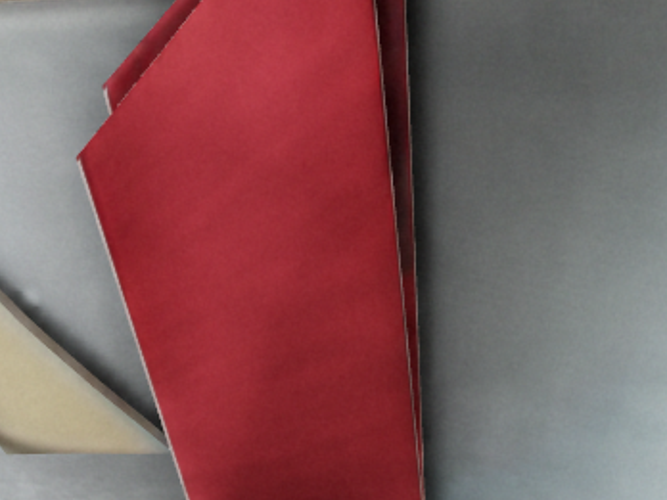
<question>For this image, determine the depth of the red strips at (x=276, y=181).</question>
<answer>0.076 m</answer>
<question>Point (x=574, y=481) and point (x=660, y=225): which one is nearer to the camera?</question>
<answer>point (x=660, y=225)</answer>
<question>What distance is there between point (x=449, y=382) and the red strips at (x=276, y=181)?</question>
<answer>0.048 m</answer>
<question>What distance separates point (x=637, y=43) from the camera?</question>
<answer>0.084 m</answer>
<question>What distance is point (x=541, y=112) from the camera at?</question>
<answer>0.088 m</answer>
<question>From where this photo was taken, how far away is point (x=449, y=382)?</question>
<answer>0.108 m</answer>
